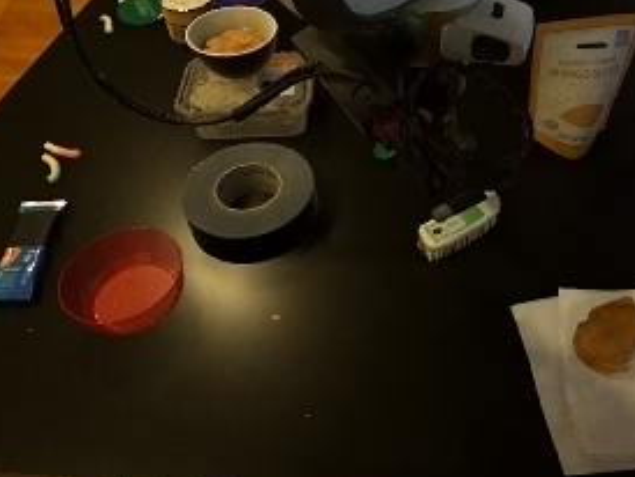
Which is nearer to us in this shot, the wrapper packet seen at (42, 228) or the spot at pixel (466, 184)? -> The spot at pixel (466, 184)
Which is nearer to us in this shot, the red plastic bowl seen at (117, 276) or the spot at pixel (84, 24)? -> The red plastic bowl seen at (117, 276)
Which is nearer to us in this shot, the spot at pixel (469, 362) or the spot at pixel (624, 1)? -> The spot at pixel (469, 362)
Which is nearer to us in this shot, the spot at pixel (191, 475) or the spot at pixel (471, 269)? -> The spot at pixel (191, 475)
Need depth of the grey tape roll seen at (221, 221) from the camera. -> 71.1 centimeters
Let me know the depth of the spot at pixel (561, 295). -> 64.0 centimeters
